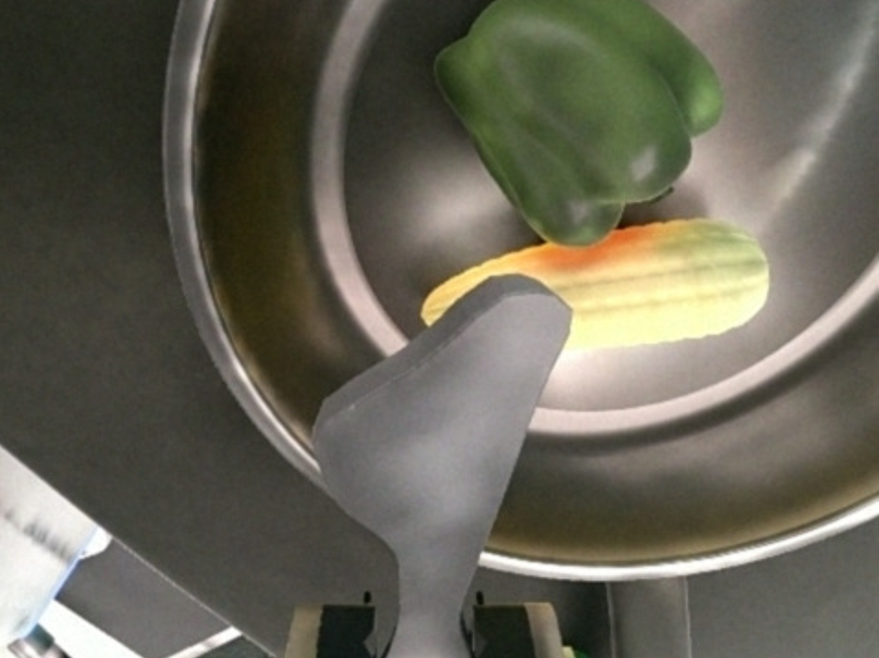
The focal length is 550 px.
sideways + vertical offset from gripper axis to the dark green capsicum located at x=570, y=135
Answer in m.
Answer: It's 0.030m to the right and 0.082m up.
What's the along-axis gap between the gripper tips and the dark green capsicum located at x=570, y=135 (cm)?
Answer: Roughly 4.6cm.
